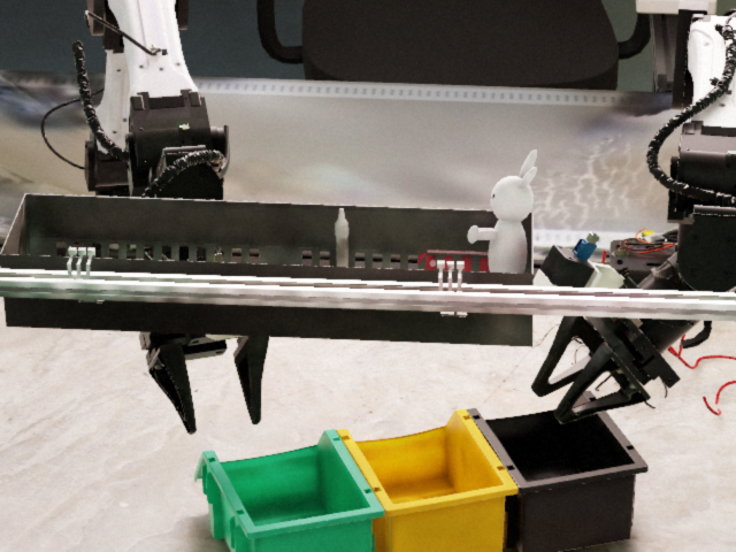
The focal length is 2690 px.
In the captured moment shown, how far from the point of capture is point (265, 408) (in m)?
2.559

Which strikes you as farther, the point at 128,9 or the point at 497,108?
the point at 497,108

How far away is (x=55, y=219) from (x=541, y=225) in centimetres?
90.6

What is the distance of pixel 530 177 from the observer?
2.031 m

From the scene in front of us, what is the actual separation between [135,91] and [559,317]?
57.8cm

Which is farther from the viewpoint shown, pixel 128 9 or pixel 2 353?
pixel 2 353

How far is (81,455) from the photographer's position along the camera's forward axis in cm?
248.0

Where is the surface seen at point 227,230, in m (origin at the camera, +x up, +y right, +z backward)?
(0.036, -0.110, -2.104)

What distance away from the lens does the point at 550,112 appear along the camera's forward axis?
10.416 ft

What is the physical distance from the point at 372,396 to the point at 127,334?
0.273 metres

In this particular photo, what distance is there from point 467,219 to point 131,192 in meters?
0.382

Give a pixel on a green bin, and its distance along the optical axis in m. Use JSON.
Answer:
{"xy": [288, 511], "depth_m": 2.393}

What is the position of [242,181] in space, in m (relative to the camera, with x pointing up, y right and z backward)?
(0.106, -0.140, -3.000)

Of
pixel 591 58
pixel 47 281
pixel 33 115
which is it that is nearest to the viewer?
pixel 47 281

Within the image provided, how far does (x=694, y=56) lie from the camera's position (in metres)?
2.399

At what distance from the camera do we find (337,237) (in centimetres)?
206.5

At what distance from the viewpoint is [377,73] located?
13.092 feet

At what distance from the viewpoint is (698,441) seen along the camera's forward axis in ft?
8.247
